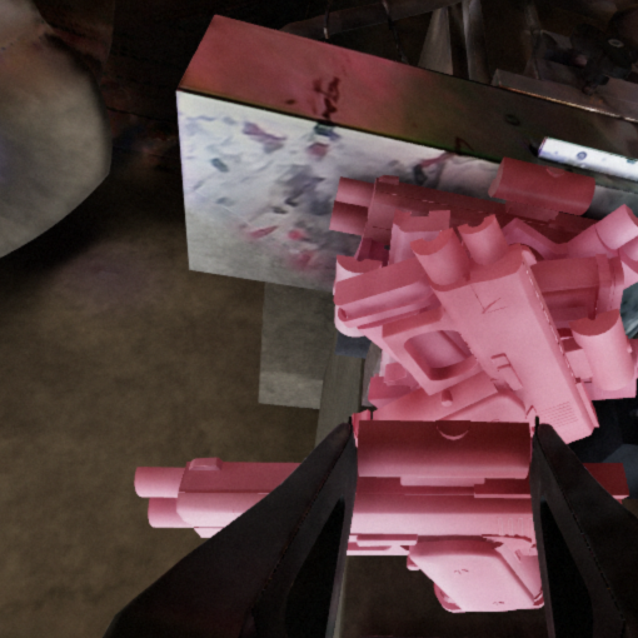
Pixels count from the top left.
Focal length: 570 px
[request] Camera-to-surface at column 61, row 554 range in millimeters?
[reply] 914 millimeters
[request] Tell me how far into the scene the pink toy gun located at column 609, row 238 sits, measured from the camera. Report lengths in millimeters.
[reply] 224 millimeters
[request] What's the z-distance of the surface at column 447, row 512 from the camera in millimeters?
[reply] 162 millimeters
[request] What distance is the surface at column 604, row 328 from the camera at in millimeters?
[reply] 205 millimeters
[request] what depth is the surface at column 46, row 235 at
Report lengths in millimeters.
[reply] 1245 millimeters
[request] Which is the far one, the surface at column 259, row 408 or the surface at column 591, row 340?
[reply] the surface at column 259, row 408
